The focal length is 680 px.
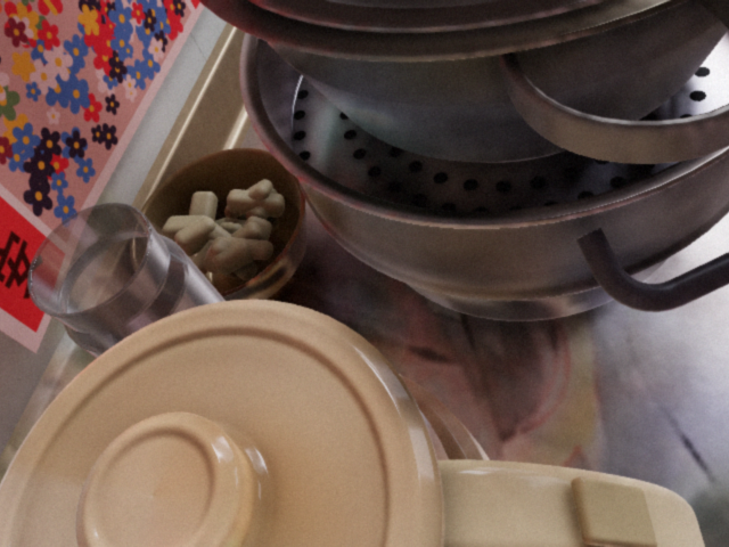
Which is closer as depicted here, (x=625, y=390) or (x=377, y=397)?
(x=377, y=397)

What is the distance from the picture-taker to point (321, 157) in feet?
1.219

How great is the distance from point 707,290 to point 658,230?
41mm

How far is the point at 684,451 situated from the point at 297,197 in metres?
0.276

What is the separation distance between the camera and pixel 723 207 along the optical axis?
307mm

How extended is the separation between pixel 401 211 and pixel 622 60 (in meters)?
0.097

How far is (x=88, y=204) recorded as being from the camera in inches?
16.98

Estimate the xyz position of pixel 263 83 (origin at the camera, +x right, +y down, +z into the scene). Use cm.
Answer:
(-5.3, -9.9, 35.6)

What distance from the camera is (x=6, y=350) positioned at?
0.388 metres

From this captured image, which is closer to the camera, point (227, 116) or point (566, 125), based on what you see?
point (566, 125)

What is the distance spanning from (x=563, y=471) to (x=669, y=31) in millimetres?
152

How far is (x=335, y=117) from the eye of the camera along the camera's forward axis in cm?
38.6

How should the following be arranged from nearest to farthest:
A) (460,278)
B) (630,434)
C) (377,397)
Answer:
(377,397) → (460,278) → (630,434)

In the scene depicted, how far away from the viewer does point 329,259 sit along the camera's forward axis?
0.473 meters

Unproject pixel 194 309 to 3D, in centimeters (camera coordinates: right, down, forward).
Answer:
(-4.5, 1.0, 18.0)

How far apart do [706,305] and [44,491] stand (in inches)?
13.93

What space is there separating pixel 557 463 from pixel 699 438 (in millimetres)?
74

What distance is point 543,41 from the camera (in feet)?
0.647

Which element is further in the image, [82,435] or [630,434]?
[630,434]

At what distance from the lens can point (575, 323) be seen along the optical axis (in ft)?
1.315

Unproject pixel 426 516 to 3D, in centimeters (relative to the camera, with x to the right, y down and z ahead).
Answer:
(1.2, 4.9, 13.6)

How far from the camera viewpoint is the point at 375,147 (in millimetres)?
365

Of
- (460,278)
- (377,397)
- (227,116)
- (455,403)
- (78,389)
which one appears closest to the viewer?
(377,397)
